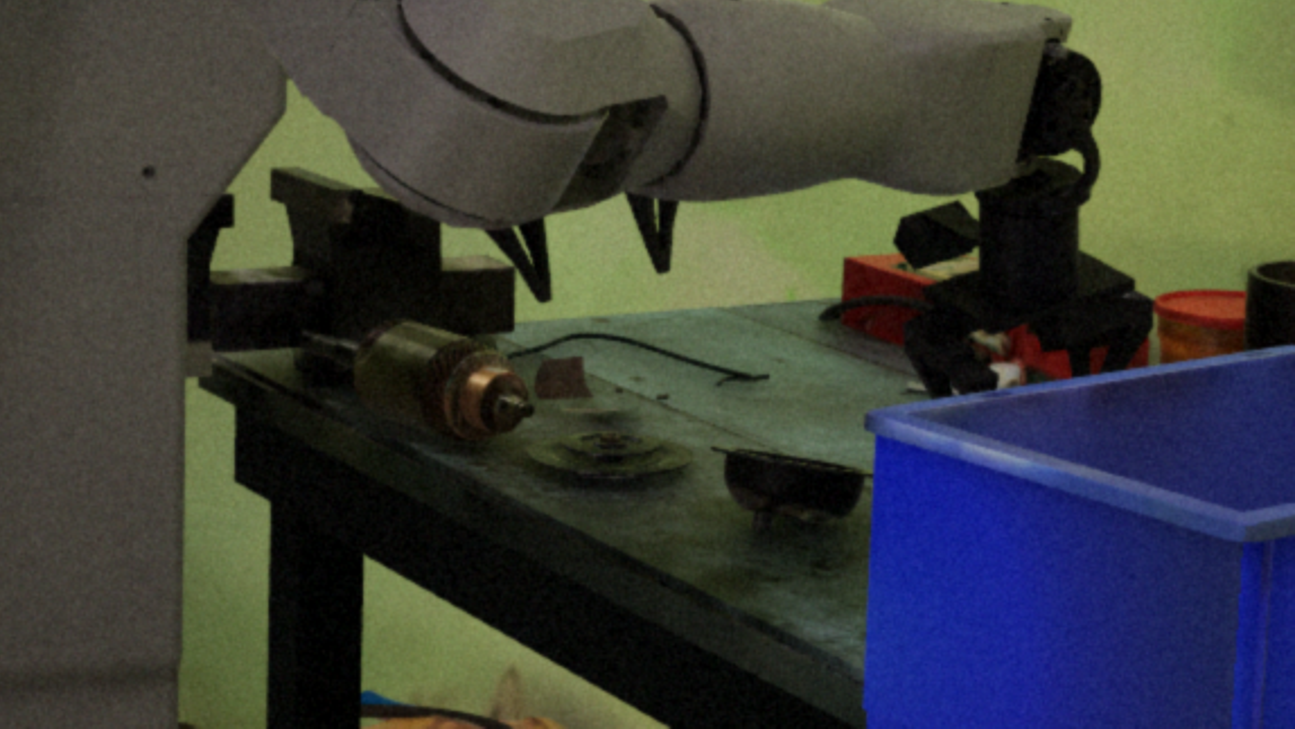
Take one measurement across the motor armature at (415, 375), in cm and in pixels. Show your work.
True span ~ 6.9 cm
Edges: (399, 421), (432, 327)
Span in pixels = sqrt((432 - 399)**2 + (421 - 327)**2) = 100 px
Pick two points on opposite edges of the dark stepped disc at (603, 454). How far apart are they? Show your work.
True span ~ 11.1 cm
Edges: (527, 454), (694, 454)
Span in pixels = 694 - 527 = 167 px
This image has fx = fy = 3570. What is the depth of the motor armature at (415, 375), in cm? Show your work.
Depth = focal length * true span / span in pixels = 3570 * 6.9 / 100 = 246.3 cm
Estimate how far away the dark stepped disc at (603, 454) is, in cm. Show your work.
Depth = focal length * true span / span in pixels = 3570 * 11.1 / 167 = 237.3 cm
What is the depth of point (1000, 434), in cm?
186.2
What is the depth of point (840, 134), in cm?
181.3
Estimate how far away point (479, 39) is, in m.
1.636
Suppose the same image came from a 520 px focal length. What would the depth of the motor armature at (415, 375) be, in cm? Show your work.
Depth = focal length * true span / span in pixels = 520 * 6.9 / 100 = 35.9 cm
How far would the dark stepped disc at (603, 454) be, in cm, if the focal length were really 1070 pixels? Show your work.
Depth = focal length * true span / span in pixels = 1070 * 11.1 / 167 = 71.1 cm
